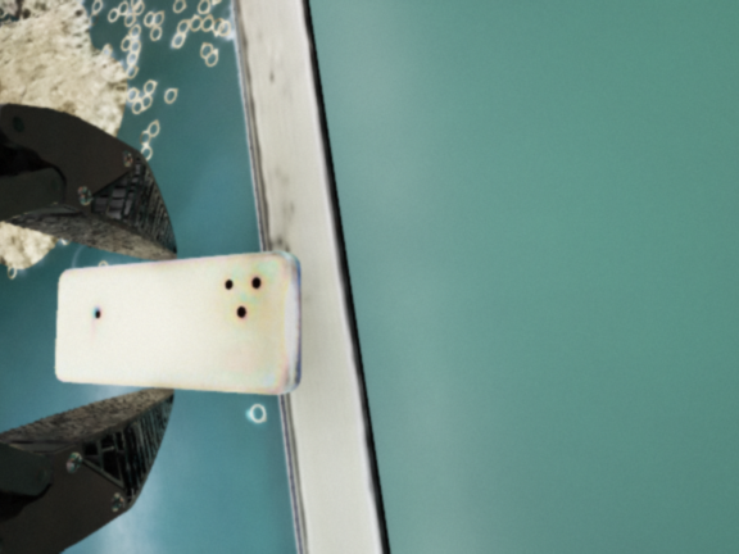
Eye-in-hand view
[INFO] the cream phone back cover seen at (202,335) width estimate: 4.9 cm
